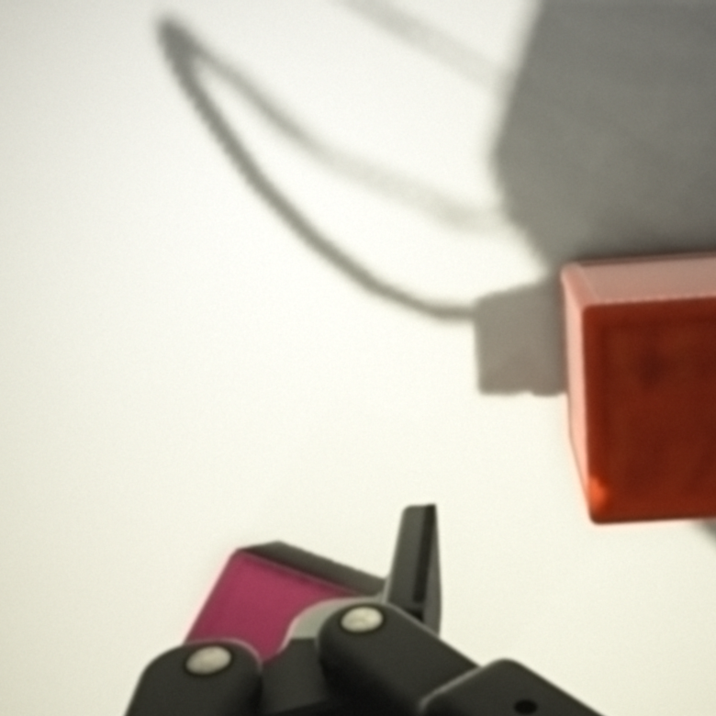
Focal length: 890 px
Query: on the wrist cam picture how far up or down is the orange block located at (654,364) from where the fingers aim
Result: Looks like 2.0 cm up.
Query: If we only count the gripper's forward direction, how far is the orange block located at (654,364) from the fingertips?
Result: 2.9 cm.
